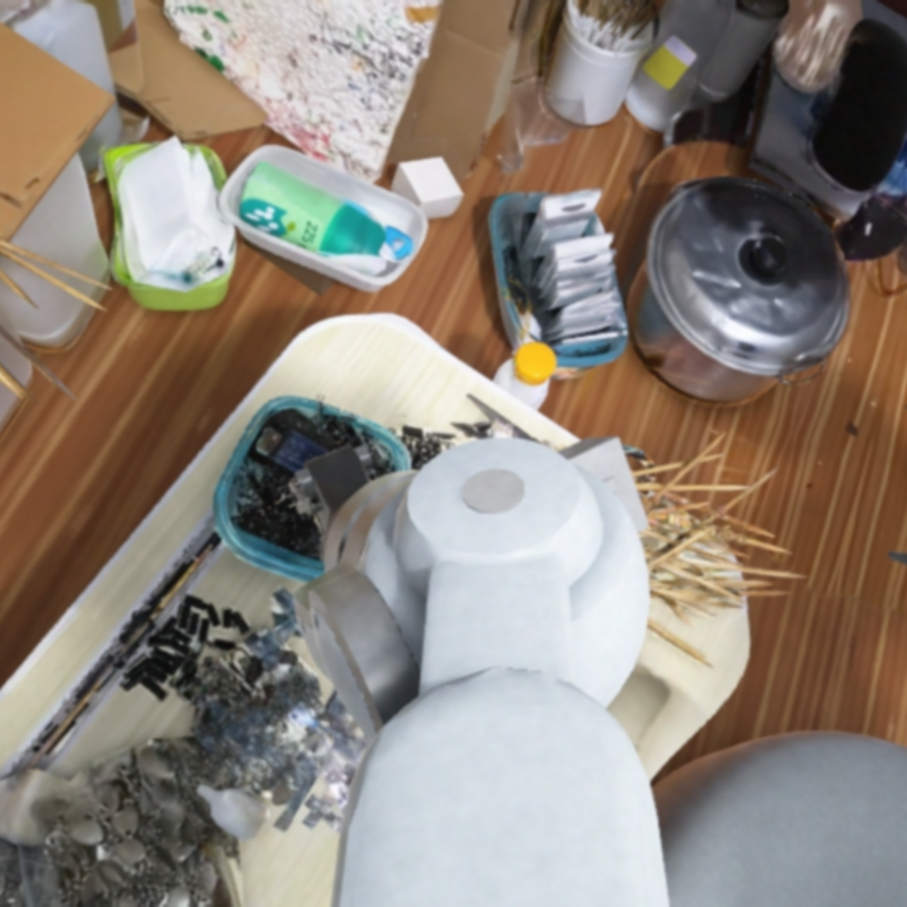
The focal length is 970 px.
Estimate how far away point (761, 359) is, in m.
1.021
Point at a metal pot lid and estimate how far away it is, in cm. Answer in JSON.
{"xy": [769, 304], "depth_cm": 102.2}
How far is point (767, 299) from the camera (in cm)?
102.2
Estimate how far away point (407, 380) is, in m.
0.746
